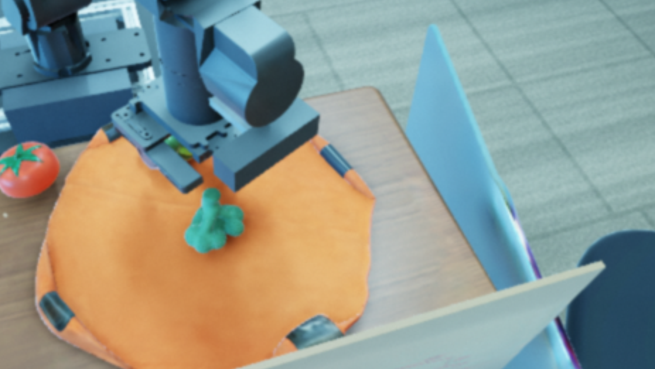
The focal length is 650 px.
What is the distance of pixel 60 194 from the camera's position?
0.64 m

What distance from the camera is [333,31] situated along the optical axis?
203.9 centimetres

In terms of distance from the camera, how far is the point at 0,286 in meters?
0.58

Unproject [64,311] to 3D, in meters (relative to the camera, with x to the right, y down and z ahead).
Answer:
(-0.226, 0.109, 0.554)

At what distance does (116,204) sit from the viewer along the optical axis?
2.092 ft

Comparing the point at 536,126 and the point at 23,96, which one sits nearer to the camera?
the point at 23,96

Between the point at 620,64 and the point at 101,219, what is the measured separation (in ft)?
6.01

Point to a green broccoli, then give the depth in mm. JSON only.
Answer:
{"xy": [210, 233], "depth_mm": 592}

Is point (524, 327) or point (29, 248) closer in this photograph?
point (524, 327)

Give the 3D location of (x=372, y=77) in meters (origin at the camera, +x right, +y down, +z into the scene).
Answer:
(0.133, -0.316, 1.916)

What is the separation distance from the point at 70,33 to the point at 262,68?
1.318 feet

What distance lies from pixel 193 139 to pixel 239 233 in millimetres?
114

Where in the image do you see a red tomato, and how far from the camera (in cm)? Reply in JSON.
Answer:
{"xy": [27, 170], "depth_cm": 60.4}

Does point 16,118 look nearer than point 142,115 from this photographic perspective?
No

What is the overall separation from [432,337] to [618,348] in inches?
19.01

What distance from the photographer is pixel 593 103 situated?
189.5 centimetres

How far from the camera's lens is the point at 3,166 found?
609mm

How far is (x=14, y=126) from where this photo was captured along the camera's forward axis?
73.8cm

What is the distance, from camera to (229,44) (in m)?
0.43
